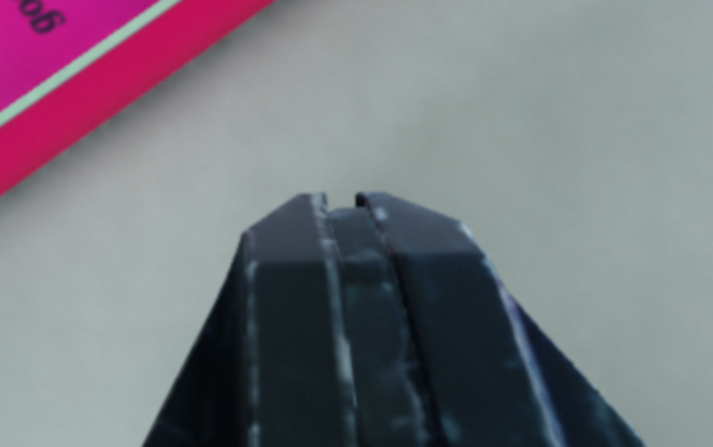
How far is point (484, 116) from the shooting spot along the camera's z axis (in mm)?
169

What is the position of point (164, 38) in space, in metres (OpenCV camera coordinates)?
(-0.031, -0.030, 0.157)

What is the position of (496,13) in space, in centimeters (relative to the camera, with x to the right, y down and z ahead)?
(2.4, -3.6, 17.3)

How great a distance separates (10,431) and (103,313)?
0.077 ft

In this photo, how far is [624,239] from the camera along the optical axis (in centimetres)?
16.5

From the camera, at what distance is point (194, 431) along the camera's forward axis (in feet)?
0.22

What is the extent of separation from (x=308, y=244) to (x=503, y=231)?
0.09 m

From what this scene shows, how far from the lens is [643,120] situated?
0.17m

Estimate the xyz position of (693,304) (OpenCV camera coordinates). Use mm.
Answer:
(51, 12, 163)

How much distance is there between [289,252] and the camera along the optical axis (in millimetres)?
77

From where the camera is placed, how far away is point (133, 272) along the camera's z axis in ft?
0.54

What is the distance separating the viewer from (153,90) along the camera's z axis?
17.0 cm

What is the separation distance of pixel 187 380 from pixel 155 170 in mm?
99

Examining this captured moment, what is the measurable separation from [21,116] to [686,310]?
0.11 meters

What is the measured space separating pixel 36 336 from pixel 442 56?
0.08 meters

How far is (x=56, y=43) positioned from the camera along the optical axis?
0.14 m

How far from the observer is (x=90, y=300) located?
0.532ft
